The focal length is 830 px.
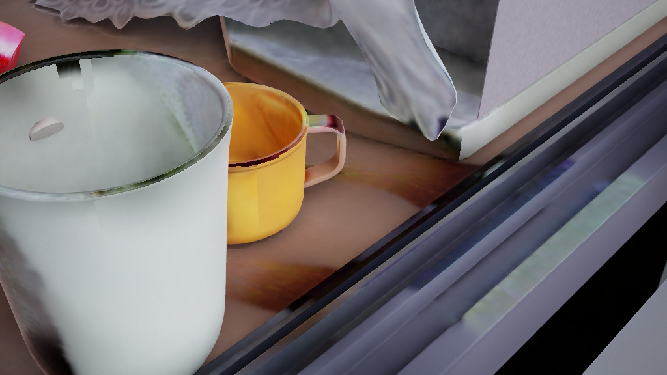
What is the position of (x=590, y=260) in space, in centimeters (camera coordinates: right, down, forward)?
(10.6, 3.0, 34.3)

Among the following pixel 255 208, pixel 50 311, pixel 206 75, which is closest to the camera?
pixel 50 311

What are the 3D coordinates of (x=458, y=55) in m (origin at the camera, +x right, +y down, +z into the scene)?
(0.071, -0.075, 0.472)

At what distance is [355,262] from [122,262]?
0.129 m

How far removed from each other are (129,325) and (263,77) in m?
0.235

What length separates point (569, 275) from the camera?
330mm

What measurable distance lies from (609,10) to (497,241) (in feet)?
0.649

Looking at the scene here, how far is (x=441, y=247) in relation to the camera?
347mm

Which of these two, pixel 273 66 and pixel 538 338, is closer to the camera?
pixel 273 66

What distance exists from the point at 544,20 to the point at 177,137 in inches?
7.97

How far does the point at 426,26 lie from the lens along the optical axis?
18.94 inches

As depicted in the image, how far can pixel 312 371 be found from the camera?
26.6 centimetres

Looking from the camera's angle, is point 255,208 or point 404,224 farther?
point 404,224

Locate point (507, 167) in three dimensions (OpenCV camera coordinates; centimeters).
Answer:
(8.4, -1.0, 40.4)

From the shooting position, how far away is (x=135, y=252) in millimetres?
243

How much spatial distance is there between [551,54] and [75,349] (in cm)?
28.1

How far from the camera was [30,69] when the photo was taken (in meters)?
0.282

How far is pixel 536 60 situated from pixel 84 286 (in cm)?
26.3

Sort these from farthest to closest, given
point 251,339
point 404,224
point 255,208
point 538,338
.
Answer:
point 538,338
point 404,224
point 255,208
point 251,339

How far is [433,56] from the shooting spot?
0.342 meters

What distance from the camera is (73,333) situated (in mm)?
261

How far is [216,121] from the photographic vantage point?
0.899ft

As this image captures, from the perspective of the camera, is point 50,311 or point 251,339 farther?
point 251,339
